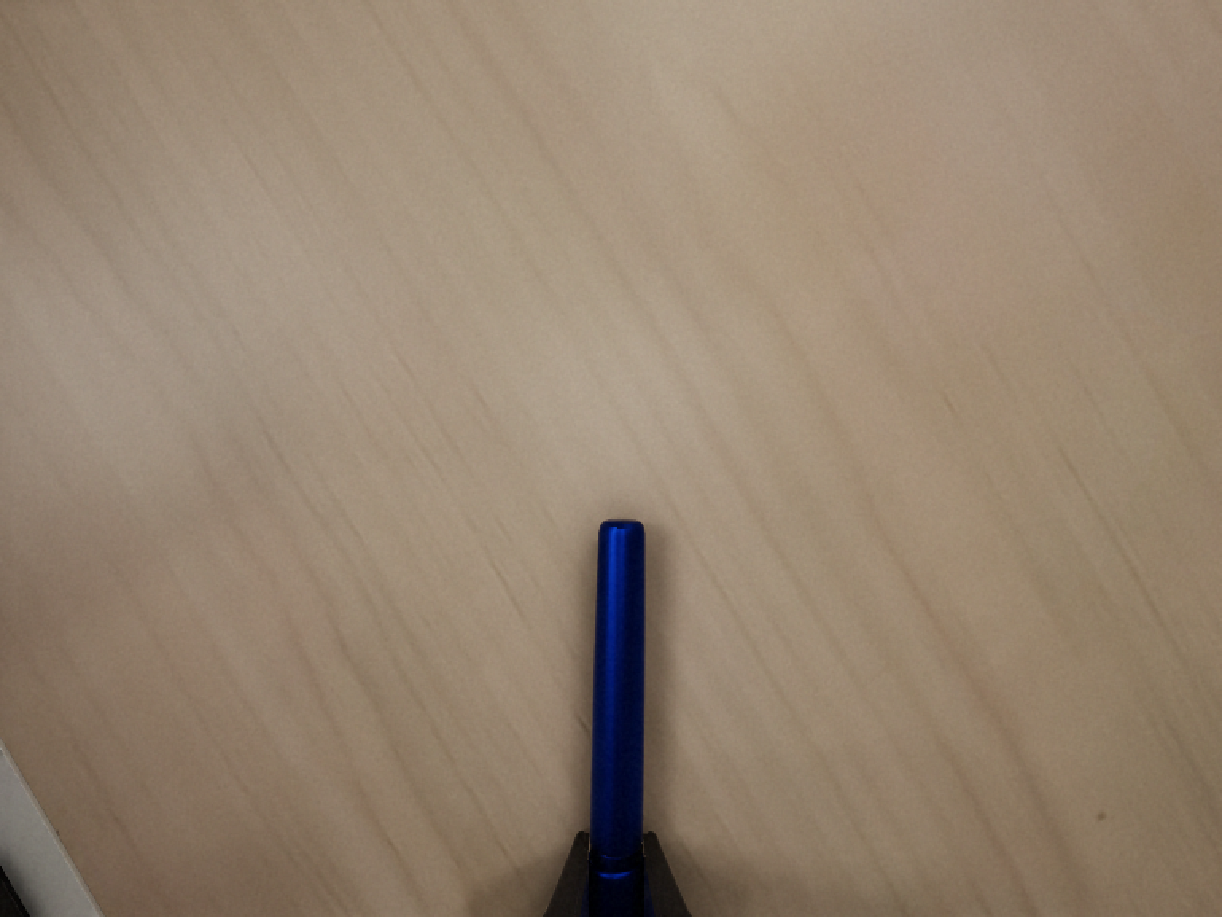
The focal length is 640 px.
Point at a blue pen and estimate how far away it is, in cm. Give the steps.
Position in the image: (626, 567)
Edges: (615, 872), (623, 519)
Size in pixels = sqrt((623 - 615)^2 + (872 - 519)^2) = 353 px
Actual size: about 7.6 cm
Depth = focal length * actual size / size in pixels = 640 * 7.6 / 353 = 13.8 cm
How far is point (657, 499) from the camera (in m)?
0.152
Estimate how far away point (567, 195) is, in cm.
15.2
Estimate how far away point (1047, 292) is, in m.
0.154
